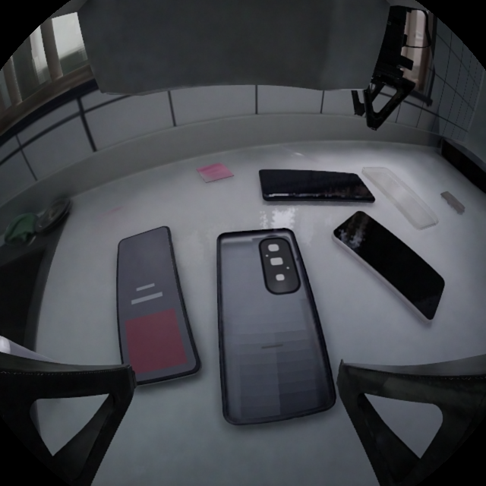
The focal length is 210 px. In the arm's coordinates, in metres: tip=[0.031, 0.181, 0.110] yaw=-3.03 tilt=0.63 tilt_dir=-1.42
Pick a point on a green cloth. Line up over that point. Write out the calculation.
Green cloth: pixel (19, 235)
Where the gripper would land: (240, 387)
Error right in the image ≈ -0.401 m
Error up in the image ≈ 0.146 m
Image right, in the arm's axes = (cos(yaw), sin(yaw)) = (cos(-3.03), sin(-3.03)) = (-0.994, -0.111)
Image up, in the arm's axes = (-sin(yaw), cos(yaw)) = (0.111, -0.994)
Move = error right * image right + error up * image up = -0.401 * (-0.994, -0.111) + 0.146 * (0.111, -0.994) = (0.415, -0.101) m
New position = tip + move = (0.031, 0.181) + (0.415, -0.101) = (0.446, 0.080) m
Distance to move = sqrt(0.415^2 + (-0.101)^2) = 0.427 m
Lined up to begin with (within 0.02 m)? 0.427 >= 0.02, so no
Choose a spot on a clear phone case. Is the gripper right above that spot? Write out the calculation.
Clear phone case: pixel (388, 178)
Where the gripper would land: (240, 387)
Error right in the image ≈ 0.265 m
Error up in the image ≈ 0.281 m
Image right, in the arm's axes = (cos(yaw), sin(yaw)) = (cos(-3.03), sin(-3.03)) = (-0.994, -0.111)
Image up, in the arm's axes = (-sin(yaw), cos(yaw)) = (0.111, -0.994)
Move = error right * image right + error up * image up = 0.265 * (-0.994, -0.111) + 0.281 * (0.111, -0.994) = (-0.232, -0.309) m
New position = tip + move = (0.031, 0.181) + (-0.232, -0.309) = (-0.201, -0.128) m
Distance to move = sqrt((-0.232)^2 + (-0.309)^2) = 0.386 m
Lined up (within 0.02 m)? 0.386 >= 0.02, so no
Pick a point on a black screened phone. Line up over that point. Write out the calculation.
Black screened phone: pixel (380, 260)
Where the gripper would land: (240, 387)
Error right in the image ≈ 0.141 m
Error up in the image ≈ 0.100 m
Image right, in the arm's axes = (cos(yaw), sin(yaw)) = (cos(-3.03), sin(-3.03)) = (-0.994, -0.111)
Image up, in the arm's axes = (-sin(yaw), cos(yaw)) = (0.111, -0.994)
Move = error right * image right + error up * image up = 0.141 * (-0.994, -0.111) + 0.100 * (0.111, -0.994) = (-0.129, -0.115) m
New position = tip + move = (0.031, 0.181) + (-0.129, -0.115) = (-0.098, 0.066) m
Distance to move = sqrt((-0.129)^2 + (-0.115)^2) = 0.173 m
Lined up to begin with (within 0.02 m)? 0.173 >= 0.02, so no
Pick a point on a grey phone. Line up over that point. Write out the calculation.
Grey phone: pixel (140, 260)
Where the gripper would land: (240, 387)
Error right in the image ≈ -0.099 m
Error up in the image ≈ 0.106 m
Image right, in the arm's axes = (cos(yaw), sin(yaw)) = (cos(-3.03), sin(-3.03)) = (-0.994, -0.111)
Image up, in the arm's axes = (-sin(yaw), cos(yaw)) = (0.111, -0.994)
Move = error right * image right + error up * image up = -0.099 * (-0.994, -0.111) + 0.106 * (0.111, -0.994) = (0.110, -0.094) m
New position = tip + move = (0.031, 0.181) + (0.110, -0.094) = (0.141, 0.087) m
Distance to move = sqrt(0.110^2 + (-0.094)^2) = 0.145 m
Lined up to begin with (within 0.02 m)? 0.145 >= 0.02, so no
